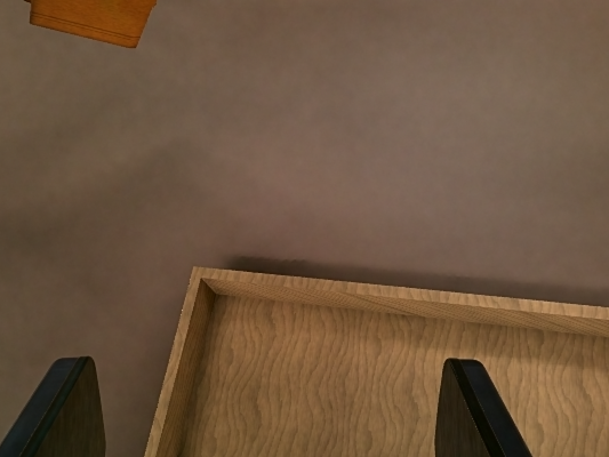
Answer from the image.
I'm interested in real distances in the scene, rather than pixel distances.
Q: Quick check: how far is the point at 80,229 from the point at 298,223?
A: 19.2 cm
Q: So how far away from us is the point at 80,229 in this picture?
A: 57.2 cm
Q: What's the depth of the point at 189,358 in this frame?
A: 47.4 cm
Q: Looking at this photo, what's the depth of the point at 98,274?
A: 54.8 cm
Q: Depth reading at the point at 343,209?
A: 52.8 cm
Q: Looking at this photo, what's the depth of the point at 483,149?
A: 52.5 cm
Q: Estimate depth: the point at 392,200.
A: 52.2 cm
